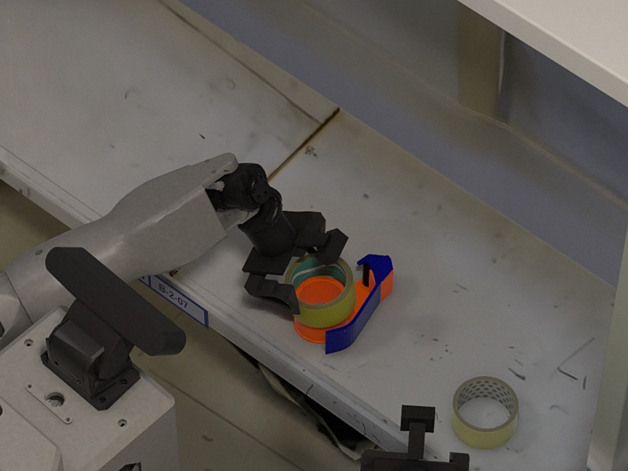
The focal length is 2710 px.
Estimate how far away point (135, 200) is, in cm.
351.8
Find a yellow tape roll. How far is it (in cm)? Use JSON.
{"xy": [297, 274], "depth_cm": 370.0}
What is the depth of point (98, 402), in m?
2.905
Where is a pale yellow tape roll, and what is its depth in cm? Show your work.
Location: (501, 391)
Endpoints: (480, 449), (488, 376)
Apparent size = sqrt((488 - 480)^2 + (449 - 376)^2) = 73 px
Physical size ≈ 9.9 cm
Distance from the camera = focal length * physical size / apparent size = 2710 * 9.9 / 73 = 367.5 cm
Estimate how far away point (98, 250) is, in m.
3.477
